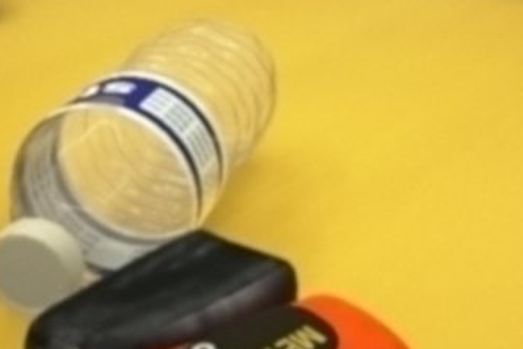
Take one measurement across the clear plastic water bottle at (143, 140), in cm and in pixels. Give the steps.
True size ≈ 5.9 cm
Opposite edges: (97, 81), (204, 219)
Size in the image = √((204 - 97)² + (219 - 81)²) = 175 px
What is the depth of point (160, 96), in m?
0.331
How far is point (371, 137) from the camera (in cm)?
48.7
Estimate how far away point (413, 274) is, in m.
0.366
